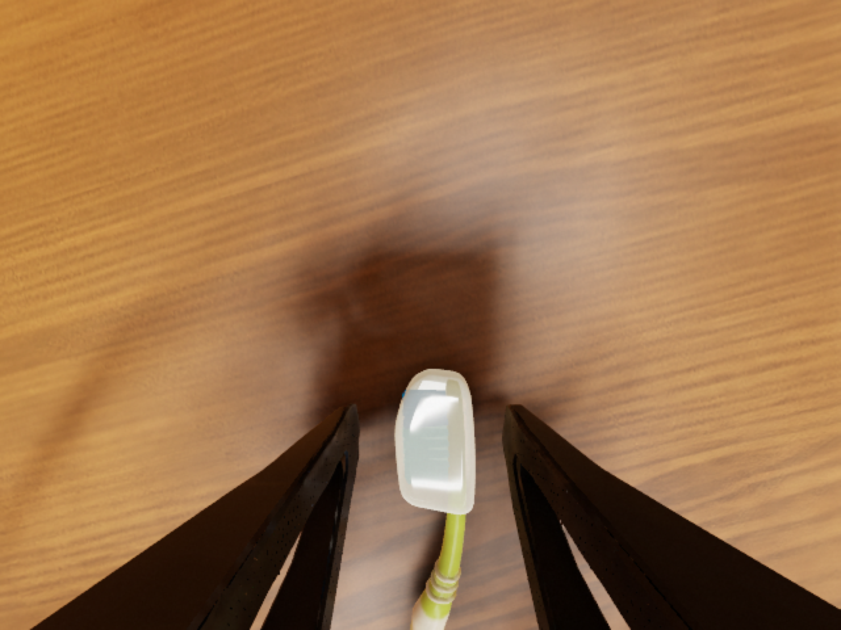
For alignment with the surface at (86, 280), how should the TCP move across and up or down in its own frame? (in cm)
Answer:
Move the gripper 11.1 cm to the left and 3.4 cm up.
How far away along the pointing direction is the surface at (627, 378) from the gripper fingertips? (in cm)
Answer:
The surface at (627, 378): 1.3 cm.
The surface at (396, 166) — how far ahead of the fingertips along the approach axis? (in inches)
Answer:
Approximately 1.4 in.
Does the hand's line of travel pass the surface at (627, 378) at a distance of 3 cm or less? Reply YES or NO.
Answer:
NO.
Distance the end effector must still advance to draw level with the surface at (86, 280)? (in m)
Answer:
About 0.025 m along the axis.
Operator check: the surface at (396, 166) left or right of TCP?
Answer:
Looks like left.
